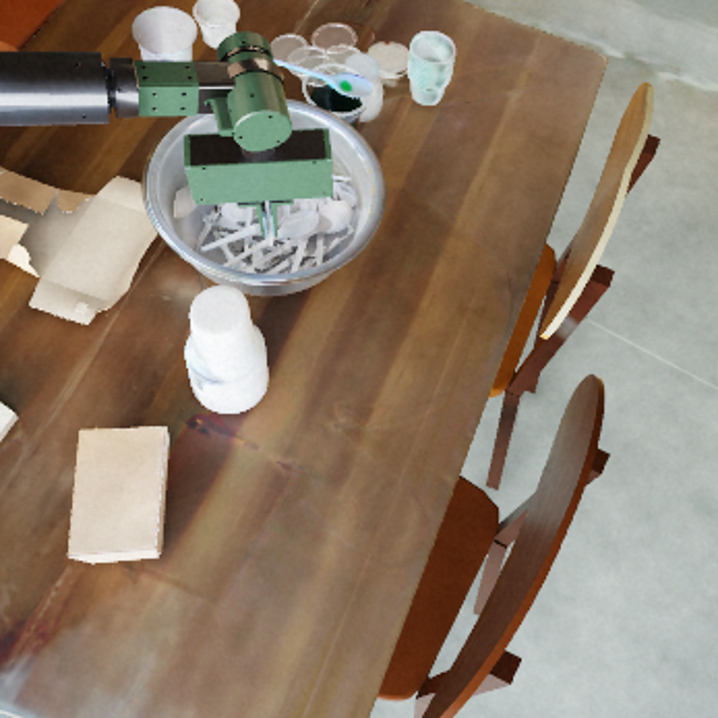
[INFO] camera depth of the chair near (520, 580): 97.9 centimetres
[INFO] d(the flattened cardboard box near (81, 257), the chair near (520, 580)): 71.7 centimetres
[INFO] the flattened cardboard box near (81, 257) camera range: 124.5 centimetres
